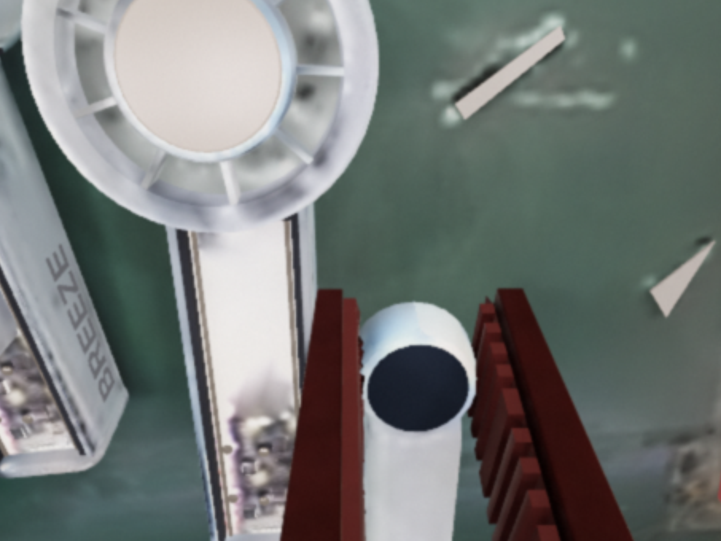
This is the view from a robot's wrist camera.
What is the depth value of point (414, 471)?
9.5 centimetres
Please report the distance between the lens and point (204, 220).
9.8 centimetres
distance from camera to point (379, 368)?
8.7 centimetres
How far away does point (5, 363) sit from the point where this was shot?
14.0 centimetres
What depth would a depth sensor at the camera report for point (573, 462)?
6.5 centimetres
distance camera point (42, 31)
8.6 centimetres
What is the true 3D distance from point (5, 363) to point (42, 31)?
9.0 centimetres
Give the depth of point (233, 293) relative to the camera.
12.7 centimetres
